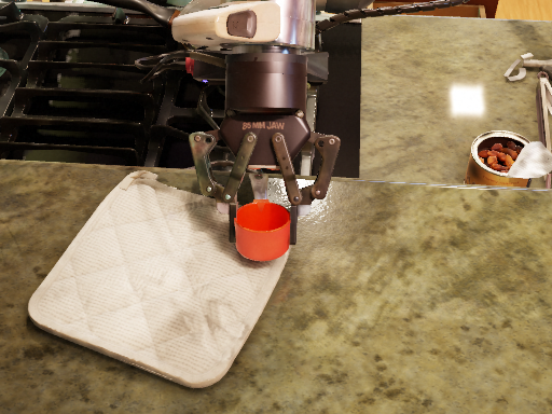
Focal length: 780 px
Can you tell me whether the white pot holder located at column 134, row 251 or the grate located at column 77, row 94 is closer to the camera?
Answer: white pot holder
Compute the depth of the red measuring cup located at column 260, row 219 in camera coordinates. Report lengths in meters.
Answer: 0.753
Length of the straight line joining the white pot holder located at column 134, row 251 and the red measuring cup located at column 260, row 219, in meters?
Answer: 0.125
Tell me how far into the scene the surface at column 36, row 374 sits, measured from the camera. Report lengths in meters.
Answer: 0.671
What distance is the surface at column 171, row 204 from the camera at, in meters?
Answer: 0.788
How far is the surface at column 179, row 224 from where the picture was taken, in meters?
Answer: 0.770
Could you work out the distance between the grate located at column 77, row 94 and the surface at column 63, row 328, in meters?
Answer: 0.516
